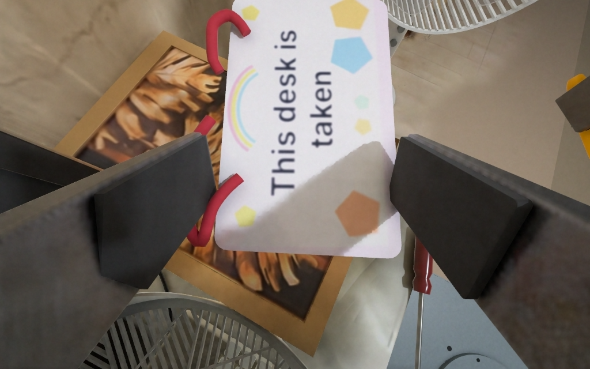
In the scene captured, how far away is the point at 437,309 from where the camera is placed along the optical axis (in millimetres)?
568

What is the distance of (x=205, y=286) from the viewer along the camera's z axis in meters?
0.185

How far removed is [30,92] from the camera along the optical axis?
210mm

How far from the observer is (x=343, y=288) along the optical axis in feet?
0.883

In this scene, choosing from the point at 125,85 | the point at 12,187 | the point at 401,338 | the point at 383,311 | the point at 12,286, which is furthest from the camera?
the point at 401,338

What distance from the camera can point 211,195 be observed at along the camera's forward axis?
9.2cm

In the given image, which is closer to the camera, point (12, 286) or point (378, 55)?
point (12, 286)

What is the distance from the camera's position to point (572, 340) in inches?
1.30

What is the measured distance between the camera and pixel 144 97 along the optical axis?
9.27 inches

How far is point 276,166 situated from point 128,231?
60mm

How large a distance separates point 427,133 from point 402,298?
1104 mm

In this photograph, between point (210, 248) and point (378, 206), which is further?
point (210, 248)

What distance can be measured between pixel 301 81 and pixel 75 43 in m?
0.282

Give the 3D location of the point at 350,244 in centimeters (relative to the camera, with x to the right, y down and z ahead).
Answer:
(2.4, 2.6, 9.0)

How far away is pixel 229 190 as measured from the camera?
0.089m

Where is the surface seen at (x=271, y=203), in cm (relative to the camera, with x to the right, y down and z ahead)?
(-1.1, 0.9, 9.3)

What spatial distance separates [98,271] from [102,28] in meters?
0.325
